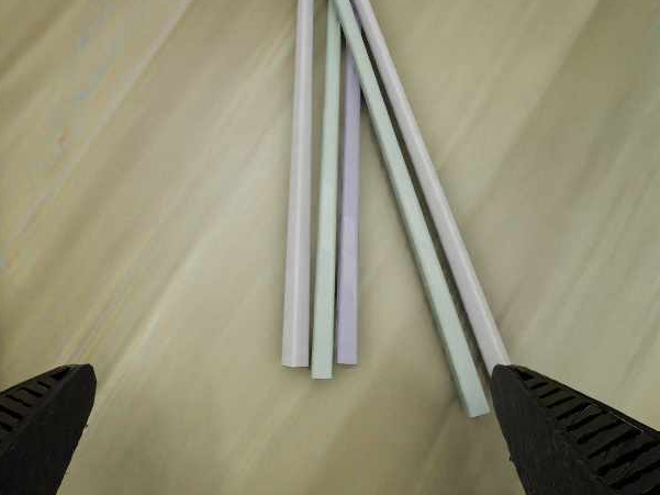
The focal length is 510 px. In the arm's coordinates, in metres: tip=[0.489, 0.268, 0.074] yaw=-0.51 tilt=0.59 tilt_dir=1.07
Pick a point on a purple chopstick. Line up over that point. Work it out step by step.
Purple chopstick: at (350, 310)
Where the gripper would land: (298, 321)
Gap right in the image ≈ 0.019 m
Gap up in the image ≈ 0.004 m
Image right, in the arm's axes = (cos(yaw), sin(yaw)) = (cos(-0.51), sin(-0.51)) = (0.873, -0.488)
Image up, in the arm's axes = (-sin(yaw), cos(yaw)) = (0.488, 0.873)
Move = gap right · image right + gap up · image up = 0.019 · (0.873, -0.488) + 0.004 · (0.488, 0.873) = (0.019, -0.006) m
Goal = tip + move = (0.489, 0.268) + (0.019, -0.006) = (0.508, 0.262) m
Length of the move = √(0.019² + (-0.006)²) = 0.01992 m
Already lined up (within 0.02 m)? 0.01992 < 0.02, so yes
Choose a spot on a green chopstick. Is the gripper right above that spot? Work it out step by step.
Green chopstick: at (325, 272)
Where the gripper would land: (298, 321)
Gap right in the image ≈ 0.010 m
Gap up in the image ≈ 0.017 m
Image right, in the arm's axes = (cos(yaw), sin(yaw)) = (cos(-0.51), sin(-0.51)) = (0.873, -0.488)
Image up, in the arm's axes = (-sin(yaw), cos(yaw)) = (0.488, 0.873)
Move = gap right · image right + gap up · image up = 0.010 · (0.873, -0.488) + 0.017 · (0.488, 0.873) = (0.017, 0.010) m
Goal = tip + move = (0.489, 0.268) + (0.017, 0.010) = (0.506, 0.278) m
Length of the move = √(0.017² + 0.010²) = 0.01972 m
Lined up (within 0.02 m)? 0.01972 < 0.02, so yes
